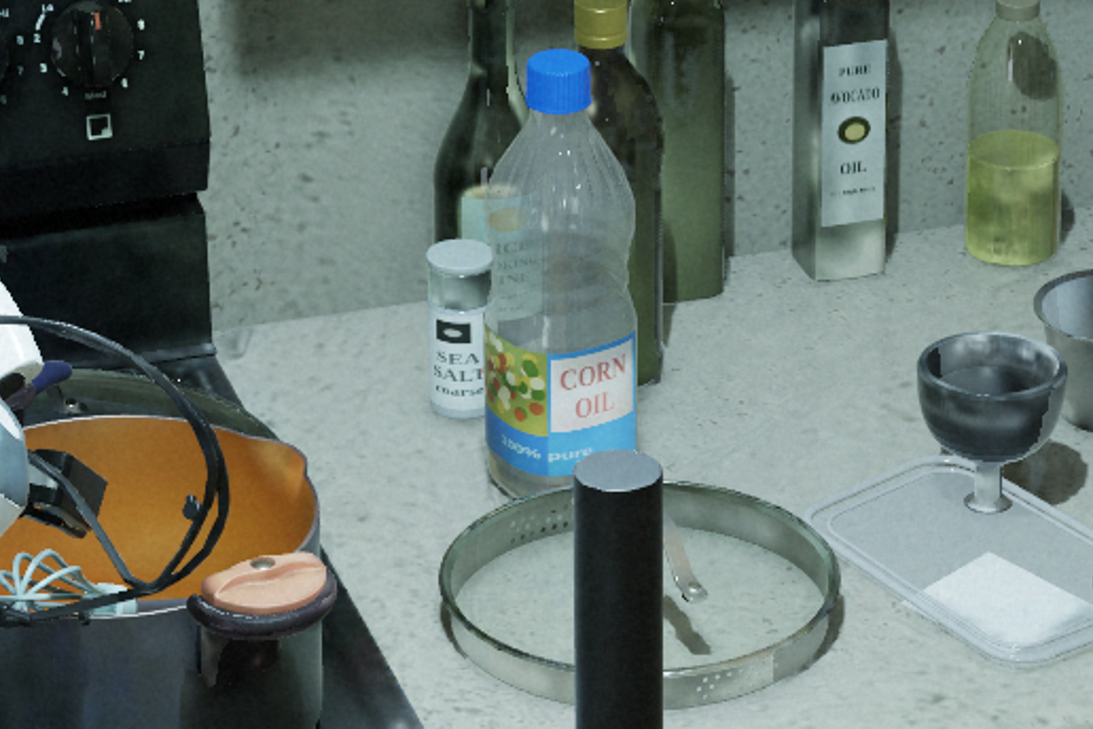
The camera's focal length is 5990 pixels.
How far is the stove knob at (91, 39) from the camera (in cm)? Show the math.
Physical span ≈ 5.1 cm
Opposite edges: (91, 0), (91, 86)
Span in pixels = 86 − 0 = 86 px
Distance = focal length × physical span / span in pixels = 5990 × 5.1 / 86 = 355.2 cm
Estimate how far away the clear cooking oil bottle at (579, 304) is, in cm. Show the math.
Physical span ≈ 8.6 cm
Opposite edges: (487, 304), (632, 304)
Span in pixels = 632 − 487 = 145 px
Distance = focal length × physical span / span in pixels = 5990 × 8.6 / 145 = 355.3 cm
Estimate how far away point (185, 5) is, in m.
3.547
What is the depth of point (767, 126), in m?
3.832
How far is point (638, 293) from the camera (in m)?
3.667
